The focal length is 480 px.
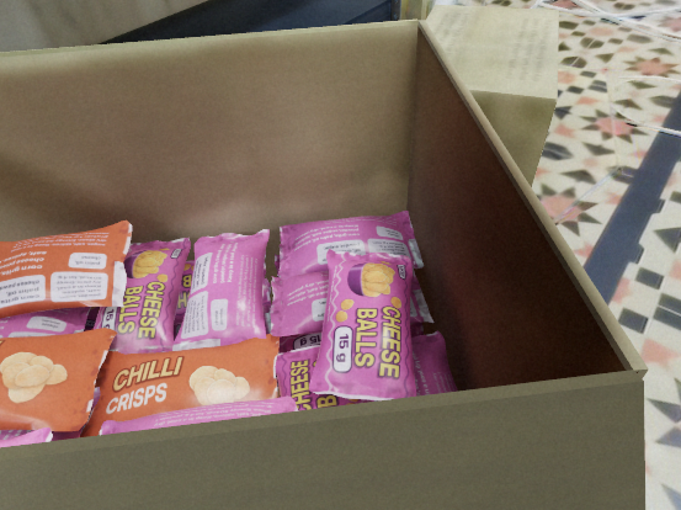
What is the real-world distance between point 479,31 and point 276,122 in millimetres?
381

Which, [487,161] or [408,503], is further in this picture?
[487,161]

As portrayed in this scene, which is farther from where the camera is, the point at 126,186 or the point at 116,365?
the point at 126,186

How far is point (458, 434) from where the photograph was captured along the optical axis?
14.0 cm

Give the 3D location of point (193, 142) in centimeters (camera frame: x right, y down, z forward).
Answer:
(-12.5, -9.7, 40.9)

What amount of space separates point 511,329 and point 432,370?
0.375 feet

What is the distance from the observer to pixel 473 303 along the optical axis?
296 mm

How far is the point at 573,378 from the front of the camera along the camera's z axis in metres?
0.14

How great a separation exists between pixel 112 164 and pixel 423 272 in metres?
0.29

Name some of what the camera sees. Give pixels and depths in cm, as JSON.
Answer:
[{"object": "pink packet", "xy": [363, 371], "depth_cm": 32.4}, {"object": "orange packet", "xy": [69, 373], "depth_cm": 34.7}]

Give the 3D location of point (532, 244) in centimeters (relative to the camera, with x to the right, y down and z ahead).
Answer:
(8.3, -0.5, 20.4)

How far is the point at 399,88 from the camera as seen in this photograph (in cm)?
39.1

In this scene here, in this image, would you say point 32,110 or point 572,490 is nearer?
point 572,490

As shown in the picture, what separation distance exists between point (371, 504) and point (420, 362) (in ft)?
0.70

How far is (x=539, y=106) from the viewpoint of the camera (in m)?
0.51

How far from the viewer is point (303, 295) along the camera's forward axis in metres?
0.40

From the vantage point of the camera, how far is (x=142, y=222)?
0.47m

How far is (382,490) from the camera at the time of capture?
5.54 inches
